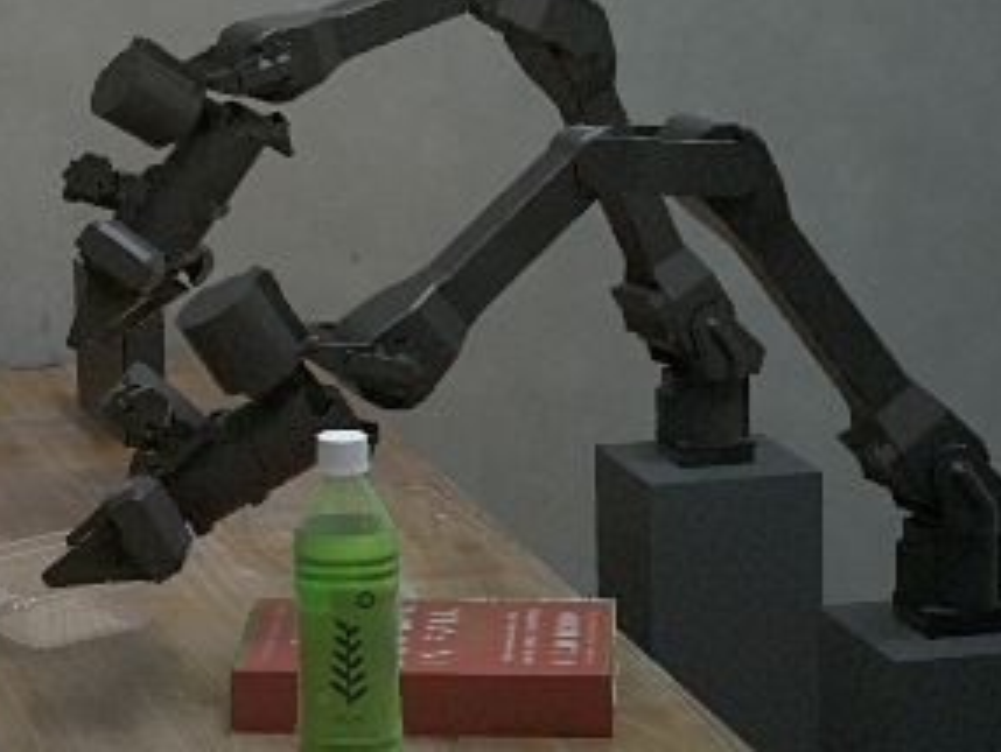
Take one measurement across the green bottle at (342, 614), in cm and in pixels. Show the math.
Real size ≈ 5.9 cm
Opposite edges: (298, 615), (398, 613)
Apparent size = sqrt((398 - 298)^2 + (615 - 613)^2) = 100 px
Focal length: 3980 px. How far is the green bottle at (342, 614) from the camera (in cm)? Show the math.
Distance = focal length * real size / apparent size = 3980 * 5.9 / 100 = 234.8 cm
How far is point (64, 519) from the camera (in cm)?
302.9
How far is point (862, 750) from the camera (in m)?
2.656
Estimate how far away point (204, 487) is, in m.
2.515
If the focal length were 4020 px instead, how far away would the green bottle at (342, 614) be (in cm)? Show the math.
Distance = focal length * real size / apparent size = 4020 * 5.9 / 100 = 237.2 cm
